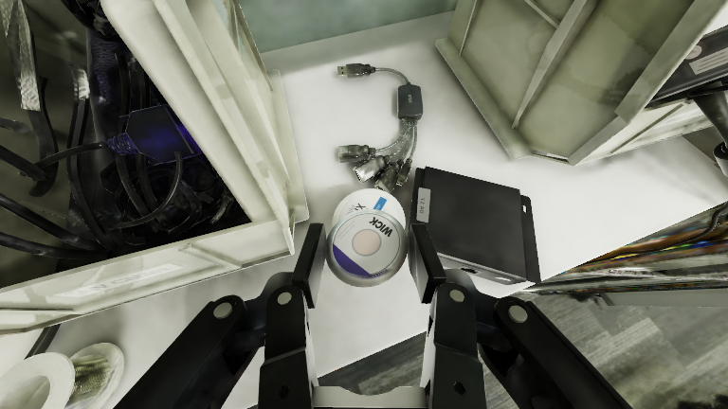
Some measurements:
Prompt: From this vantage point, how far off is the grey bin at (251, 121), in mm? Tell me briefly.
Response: About 149 mm from the camera.

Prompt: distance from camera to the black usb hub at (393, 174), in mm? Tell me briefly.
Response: It's about 215 mm away.

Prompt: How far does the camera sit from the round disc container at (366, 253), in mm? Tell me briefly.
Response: 113 mm or so.

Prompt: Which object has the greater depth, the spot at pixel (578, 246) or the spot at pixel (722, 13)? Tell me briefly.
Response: That's the spot at pixel (578, 246).

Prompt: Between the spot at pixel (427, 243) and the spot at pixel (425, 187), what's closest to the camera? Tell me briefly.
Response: The spot at pixel (427, 243) is closer to the camera.

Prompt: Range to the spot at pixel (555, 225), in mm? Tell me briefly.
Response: Roughly 203 mm from the viewpoint.

